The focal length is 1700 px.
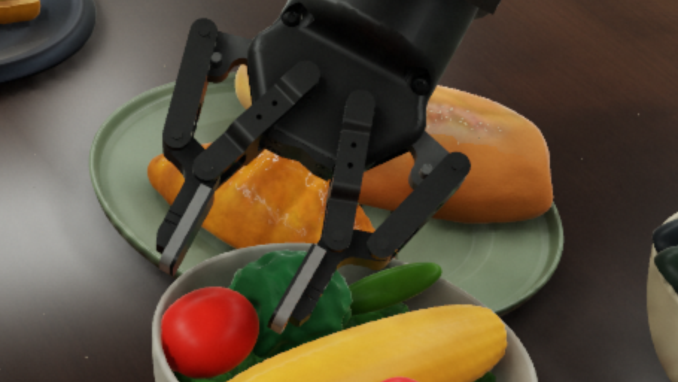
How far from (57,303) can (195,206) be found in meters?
0.15

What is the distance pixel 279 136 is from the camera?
2.387ft

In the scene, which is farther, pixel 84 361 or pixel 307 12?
pixel 84 361

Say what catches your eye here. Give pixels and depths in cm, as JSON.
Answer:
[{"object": "tomato", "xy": [222, 326], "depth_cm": 71.6}]

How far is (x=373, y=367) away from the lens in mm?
701

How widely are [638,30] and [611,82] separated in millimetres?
103

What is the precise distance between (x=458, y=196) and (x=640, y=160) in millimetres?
193

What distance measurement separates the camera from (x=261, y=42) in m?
0.74

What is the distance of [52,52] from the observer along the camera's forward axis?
102.7 cm

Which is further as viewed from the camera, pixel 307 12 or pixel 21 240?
pixel 21 240

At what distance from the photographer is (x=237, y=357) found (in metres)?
0.72

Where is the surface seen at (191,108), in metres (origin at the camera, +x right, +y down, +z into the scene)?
(-0.063, -0.035, 0.725)

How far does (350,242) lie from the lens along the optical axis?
0.72 m

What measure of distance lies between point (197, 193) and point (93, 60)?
1.198 feet

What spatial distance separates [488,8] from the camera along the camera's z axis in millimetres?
702

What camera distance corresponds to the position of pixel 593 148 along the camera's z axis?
108.6cm

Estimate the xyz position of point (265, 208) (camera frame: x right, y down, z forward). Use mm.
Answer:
(-37, 9, 867)
